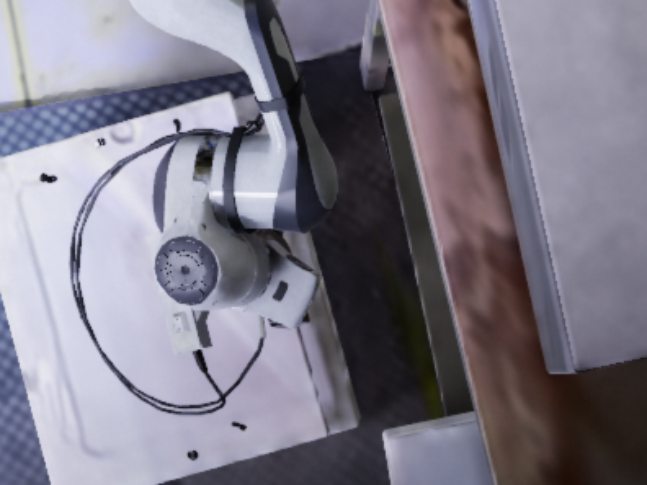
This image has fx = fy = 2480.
How far back from the lens is the point at (590,33)?
[1] 2.09 m [2] 1.08 m
1
How far back from the lens is the point at (200,8)?
[1] 1.18 m [2] 2.37 m
2
How far back from the lens is the point at (71,369)?
[1] 1.03 m [2] 2.75 m [3] 1.68 m [4] 0.63 m
2
How far back from the lens is the point at (304,188)?
[1] 3.55 m [2] 2.45 m [3] 1.69 m [4] 1.16 m
2
How far back from the lens is the point at (319,374)?
[1] 2.89 m [2] 1.48 m
1
How far back from the lens is the point at (182,266)?
[1] 2.46 m [2] 3.47 m
1
